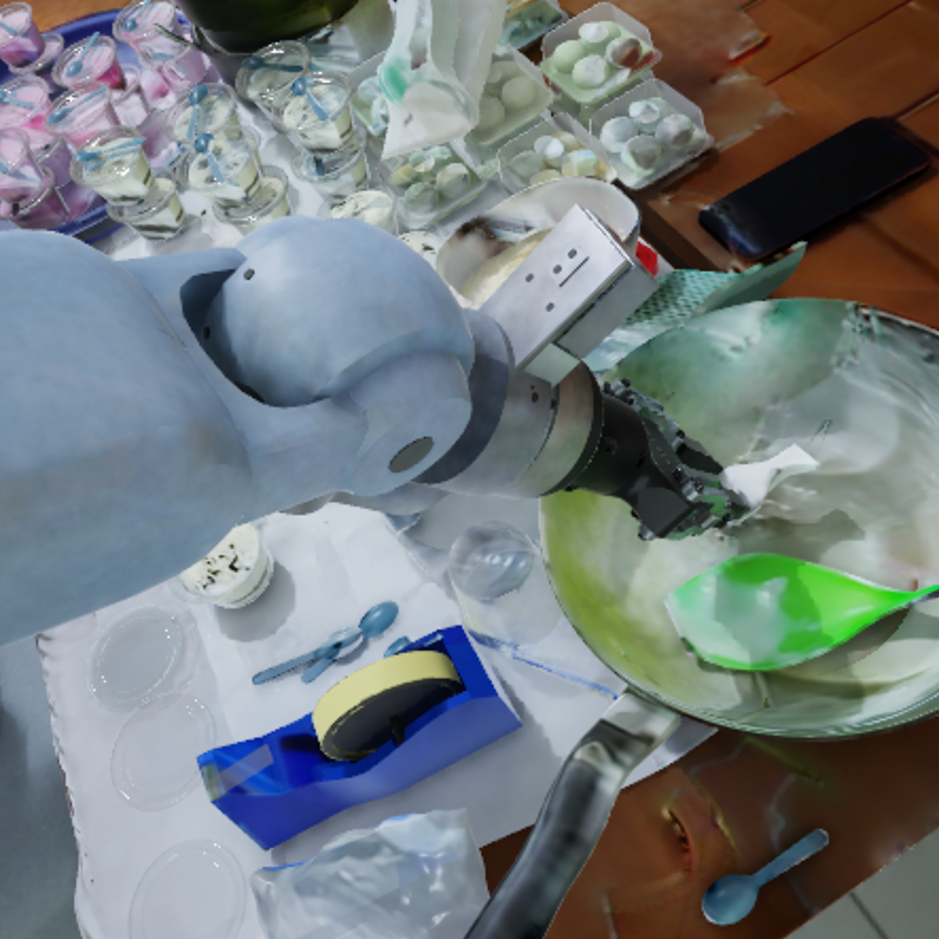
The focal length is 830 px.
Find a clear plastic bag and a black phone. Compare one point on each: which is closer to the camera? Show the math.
Clear plastic bag: pixel (420, 861), depth ≈ 45.5 cm
Black phone: pixel (815, 202), depth ≈ 66.7 cm
Depths: 45.5 < 66.7
Closer: clear plastic bag
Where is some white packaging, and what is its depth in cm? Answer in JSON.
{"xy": [441, 47], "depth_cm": 66.9}
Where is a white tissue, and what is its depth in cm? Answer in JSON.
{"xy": [753, 477], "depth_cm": 50.7}
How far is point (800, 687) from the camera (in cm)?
48.2
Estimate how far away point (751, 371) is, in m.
0.561
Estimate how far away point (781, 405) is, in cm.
56.6
